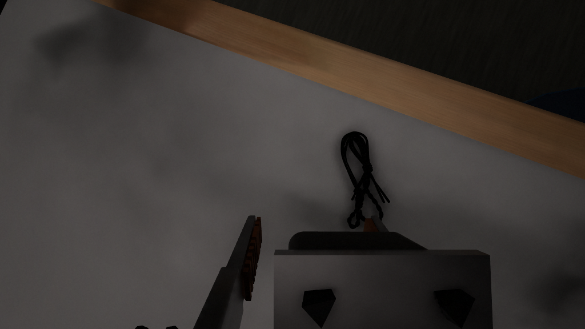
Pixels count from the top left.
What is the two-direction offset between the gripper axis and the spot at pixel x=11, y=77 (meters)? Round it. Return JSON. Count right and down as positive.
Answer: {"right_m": -0.28, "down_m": -0.08}
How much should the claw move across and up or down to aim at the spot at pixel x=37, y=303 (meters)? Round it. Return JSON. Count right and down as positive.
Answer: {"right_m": -0.23, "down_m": 0.10}
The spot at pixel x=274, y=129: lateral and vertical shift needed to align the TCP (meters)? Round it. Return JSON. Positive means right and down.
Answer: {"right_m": -0.03, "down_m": -0.04}
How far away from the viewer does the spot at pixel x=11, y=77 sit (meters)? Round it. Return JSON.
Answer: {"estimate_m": 0.21}
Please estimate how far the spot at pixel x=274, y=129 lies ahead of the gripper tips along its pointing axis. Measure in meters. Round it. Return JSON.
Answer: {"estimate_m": 0.07}
